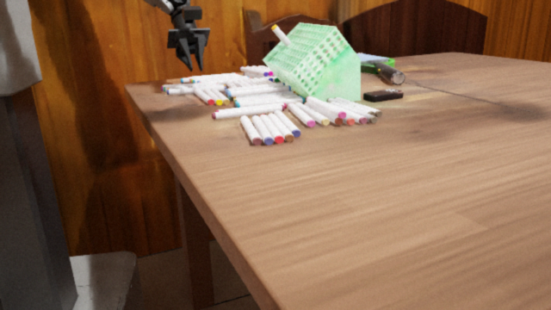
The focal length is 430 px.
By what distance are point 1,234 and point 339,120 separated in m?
0.74

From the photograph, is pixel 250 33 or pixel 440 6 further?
pixel 440 6

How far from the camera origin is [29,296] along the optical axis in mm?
953

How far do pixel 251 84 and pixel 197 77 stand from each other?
21.9cm

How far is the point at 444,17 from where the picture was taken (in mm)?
1831

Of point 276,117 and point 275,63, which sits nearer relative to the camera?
point 276,117

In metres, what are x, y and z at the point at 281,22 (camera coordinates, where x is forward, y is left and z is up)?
(1.596, -0.021, 0.494)

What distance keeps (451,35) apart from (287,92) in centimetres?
120.1

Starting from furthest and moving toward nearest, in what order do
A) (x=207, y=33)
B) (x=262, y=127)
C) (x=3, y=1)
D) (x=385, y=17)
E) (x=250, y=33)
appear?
(x=385, y=17) > (x=250, y=33) > (x=207, y=33) > (x=3, y=1) > (x=262, y=127)

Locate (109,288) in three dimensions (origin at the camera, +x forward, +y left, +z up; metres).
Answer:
(1.125, 0.437, -0.353)

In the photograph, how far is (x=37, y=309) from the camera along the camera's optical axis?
96.7 centimetres

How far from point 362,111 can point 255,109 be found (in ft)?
0.70

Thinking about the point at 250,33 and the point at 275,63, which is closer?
the point at 275,63

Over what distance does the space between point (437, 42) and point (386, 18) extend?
0.29m

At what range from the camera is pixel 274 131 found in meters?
0.70

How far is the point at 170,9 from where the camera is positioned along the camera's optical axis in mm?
1092

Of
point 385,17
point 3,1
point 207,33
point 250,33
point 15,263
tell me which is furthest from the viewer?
point 385,17

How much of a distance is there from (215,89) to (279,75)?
16.3cm

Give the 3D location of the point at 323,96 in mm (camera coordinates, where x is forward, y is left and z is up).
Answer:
(933, -104, 127)

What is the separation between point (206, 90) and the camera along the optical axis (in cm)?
105.6

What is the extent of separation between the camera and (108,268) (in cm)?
120.9

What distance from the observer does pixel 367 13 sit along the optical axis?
1704mm

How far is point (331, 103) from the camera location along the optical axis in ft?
2.92
